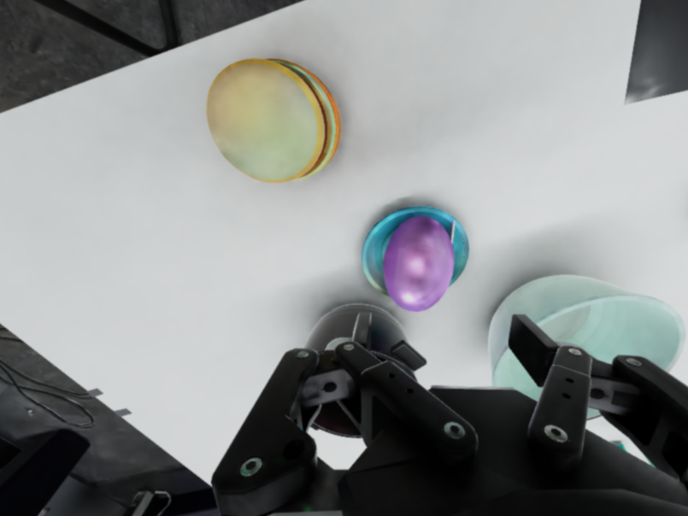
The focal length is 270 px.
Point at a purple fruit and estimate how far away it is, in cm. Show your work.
Location: (411, 252)
Edges: (418, 216), (418, 311)
Size in the image = 311 - 216 = 95 px
True size: about 7.7 cm
Depth = focal length * true size / size in the image = 270 * 7.7 / 95 = 21.9 cm
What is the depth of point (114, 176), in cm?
21.8
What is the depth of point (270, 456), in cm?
6.7
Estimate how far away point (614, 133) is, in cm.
21.9
